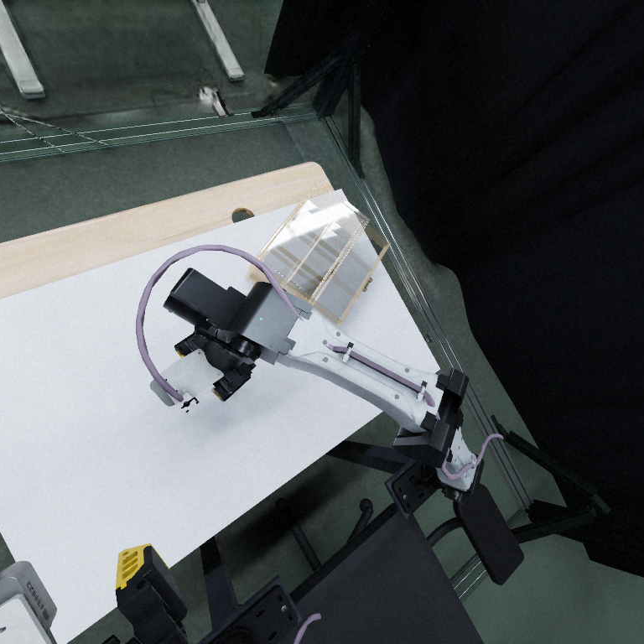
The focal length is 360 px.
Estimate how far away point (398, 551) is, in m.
0.897
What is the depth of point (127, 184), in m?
1.284
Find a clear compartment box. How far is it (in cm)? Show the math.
Pixel: (328, 260)
Edge pixels: (285, 220), (367, 286)
Apparent span = sqrt((367 - 285)^2 + (286 - 220)^2) = 105 px
True span ≈ 20.3 cm
Depth = focal length * true span / apparent span = 360 * 20.3 / 105 = 69.6 cm
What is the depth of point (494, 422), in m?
1.633
